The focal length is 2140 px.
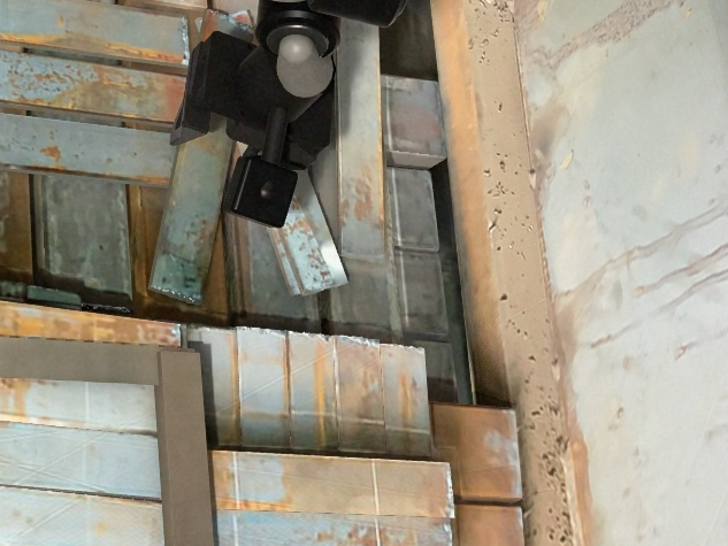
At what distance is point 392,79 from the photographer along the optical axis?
5.962 feet

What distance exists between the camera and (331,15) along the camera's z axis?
1.436 meters

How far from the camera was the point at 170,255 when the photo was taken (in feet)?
5.229

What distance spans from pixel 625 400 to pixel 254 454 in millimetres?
338

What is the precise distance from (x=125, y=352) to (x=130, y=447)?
64mm

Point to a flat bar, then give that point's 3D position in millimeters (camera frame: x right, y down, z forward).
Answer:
(355, 227), at (-6, -36, 1696)

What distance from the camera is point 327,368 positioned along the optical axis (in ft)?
5.136

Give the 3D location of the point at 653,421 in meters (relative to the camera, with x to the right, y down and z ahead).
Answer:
(0.222, 0.114, 1.641)

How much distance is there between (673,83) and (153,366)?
0.482 metres

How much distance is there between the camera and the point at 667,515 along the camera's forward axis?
1.618 metres

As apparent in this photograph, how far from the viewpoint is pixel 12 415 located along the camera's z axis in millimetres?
1390

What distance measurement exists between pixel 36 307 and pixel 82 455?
10.4 cm

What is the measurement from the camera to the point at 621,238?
169.3cm

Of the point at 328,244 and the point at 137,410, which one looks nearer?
the point at 137,410

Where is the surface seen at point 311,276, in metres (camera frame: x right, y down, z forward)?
(-0.041, 0.003, 1.650)

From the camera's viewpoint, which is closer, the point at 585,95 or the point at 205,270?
the point at 205,270

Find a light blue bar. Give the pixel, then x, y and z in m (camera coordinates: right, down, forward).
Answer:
(69, 16), at (-0.221, -0.193, 1.609)

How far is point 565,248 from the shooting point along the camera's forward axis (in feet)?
5.755

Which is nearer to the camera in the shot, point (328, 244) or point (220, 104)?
point (220, 104)
